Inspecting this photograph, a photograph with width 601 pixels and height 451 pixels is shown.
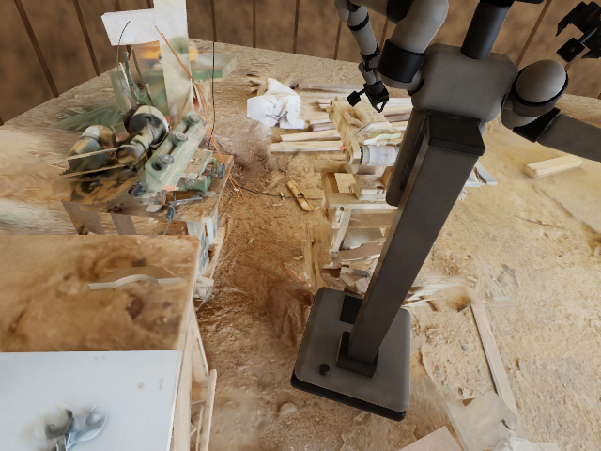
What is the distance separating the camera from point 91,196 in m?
1.246

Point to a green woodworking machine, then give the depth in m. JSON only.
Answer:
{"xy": [151, 188], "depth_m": 1.128}

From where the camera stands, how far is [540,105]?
26.19 inches

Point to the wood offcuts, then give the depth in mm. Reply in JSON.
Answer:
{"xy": [326, 272], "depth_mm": 1549}

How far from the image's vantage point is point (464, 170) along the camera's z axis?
68.4cm

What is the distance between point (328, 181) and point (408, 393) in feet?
3.064

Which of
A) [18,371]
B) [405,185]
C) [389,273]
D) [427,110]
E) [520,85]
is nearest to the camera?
[18,371]

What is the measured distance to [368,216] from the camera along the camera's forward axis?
1.532 meters

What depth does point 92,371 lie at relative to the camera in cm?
56.4

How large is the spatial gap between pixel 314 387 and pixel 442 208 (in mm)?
978

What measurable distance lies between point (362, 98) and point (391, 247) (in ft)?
3.393

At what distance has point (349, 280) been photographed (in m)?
1.483

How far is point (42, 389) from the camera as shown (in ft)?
1.761

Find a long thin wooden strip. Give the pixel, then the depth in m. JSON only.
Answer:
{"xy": [486, 330], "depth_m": 1.768}

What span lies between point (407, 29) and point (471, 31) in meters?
0.131

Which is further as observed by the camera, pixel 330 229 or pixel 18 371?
pixel 330 229

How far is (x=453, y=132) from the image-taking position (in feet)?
2.233

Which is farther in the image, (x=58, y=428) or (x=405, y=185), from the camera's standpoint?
(x=405, y=185)

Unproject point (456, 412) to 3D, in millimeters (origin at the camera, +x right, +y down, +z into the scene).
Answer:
(519, 622, 1083)

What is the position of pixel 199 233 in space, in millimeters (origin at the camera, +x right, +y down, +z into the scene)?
(-456, 36, 1473)
